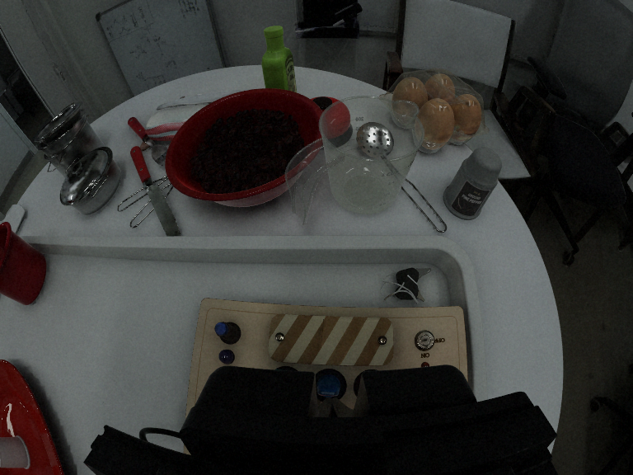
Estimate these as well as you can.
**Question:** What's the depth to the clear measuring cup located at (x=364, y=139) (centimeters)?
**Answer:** roughly 25.5 centimeters

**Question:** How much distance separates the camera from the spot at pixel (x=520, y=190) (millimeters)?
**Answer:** roughly 1156 millimeters

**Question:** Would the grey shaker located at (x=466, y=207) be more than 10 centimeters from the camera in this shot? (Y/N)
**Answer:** Y

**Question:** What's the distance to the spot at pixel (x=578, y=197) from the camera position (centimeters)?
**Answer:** roughly 62.8 centimeters

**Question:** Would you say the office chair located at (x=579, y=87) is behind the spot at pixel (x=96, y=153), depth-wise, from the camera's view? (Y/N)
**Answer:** Y

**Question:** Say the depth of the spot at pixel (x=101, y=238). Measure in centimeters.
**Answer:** roughly 22.7 centimeters

